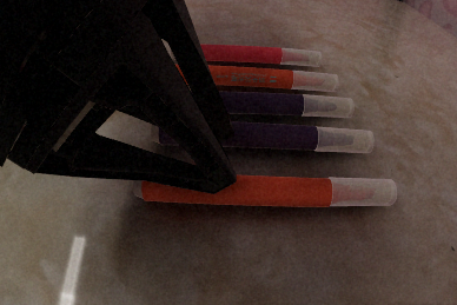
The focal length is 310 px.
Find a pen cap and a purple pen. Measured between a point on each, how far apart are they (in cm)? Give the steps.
Pen cap: at (291, 59), depth: about 26.8 cm
Purple pen: at (250, 101), depth: about 20.1 cm
Offset in the image plane: about 6.0 cm
Depth offset = 26.8 - 20.1 = 6.7 cm
Straight-line distance = sqrt(offset in the image plane^2 + depth offset^2) = sqrt(6.0^2 + 6.7^2) = 9.0 cm
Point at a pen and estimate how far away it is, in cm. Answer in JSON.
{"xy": [225, 50], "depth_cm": 25.7}
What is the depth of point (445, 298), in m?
0.124
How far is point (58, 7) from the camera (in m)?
0.052
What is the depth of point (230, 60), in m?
0.264
